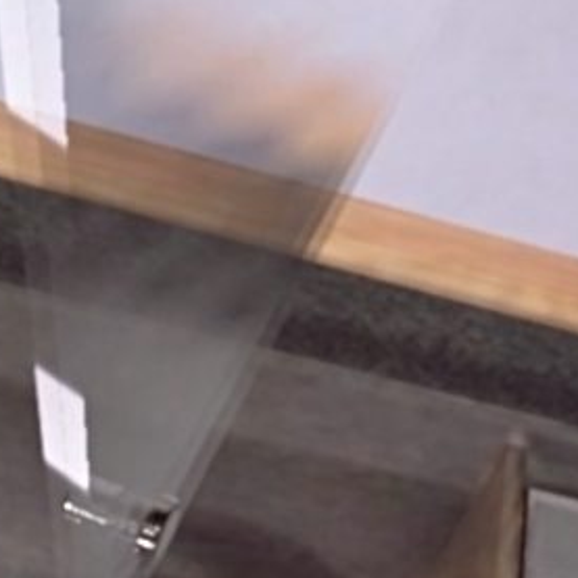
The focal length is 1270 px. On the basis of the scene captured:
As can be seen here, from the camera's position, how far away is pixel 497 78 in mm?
386

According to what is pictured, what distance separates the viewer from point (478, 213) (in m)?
0.43

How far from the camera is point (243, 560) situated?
6.581ft

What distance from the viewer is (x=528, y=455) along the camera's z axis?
1.66 metres

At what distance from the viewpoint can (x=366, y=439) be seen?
169.5 cm

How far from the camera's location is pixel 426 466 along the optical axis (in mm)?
1718

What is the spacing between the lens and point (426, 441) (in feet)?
5.49

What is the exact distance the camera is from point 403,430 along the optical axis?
166.5cm

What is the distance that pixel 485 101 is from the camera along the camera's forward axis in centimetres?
39.4
